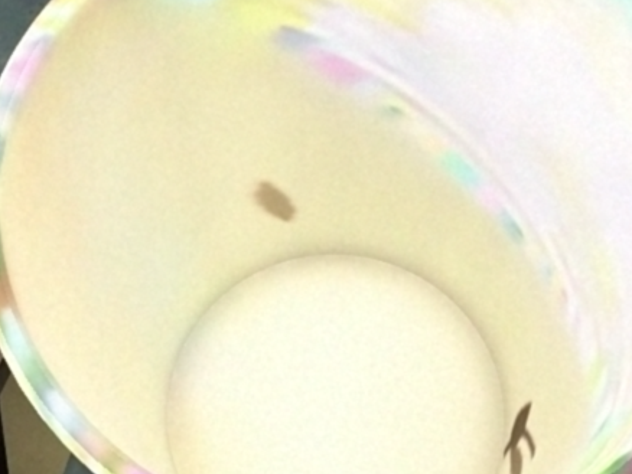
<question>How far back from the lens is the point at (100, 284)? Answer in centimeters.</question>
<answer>about 15.3 cm</answer>
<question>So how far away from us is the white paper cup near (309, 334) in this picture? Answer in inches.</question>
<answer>about 7.8 in</answer>
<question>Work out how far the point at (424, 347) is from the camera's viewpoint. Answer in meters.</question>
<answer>about 0.197 m</answer>
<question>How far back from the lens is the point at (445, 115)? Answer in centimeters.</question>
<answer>about 16.6 cm</answer>
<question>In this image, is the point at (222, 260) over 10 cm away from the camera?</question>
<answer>yes</answer>
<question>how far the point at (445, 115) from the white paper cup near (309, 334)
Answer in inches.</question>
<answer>about 1.9 in</answer>
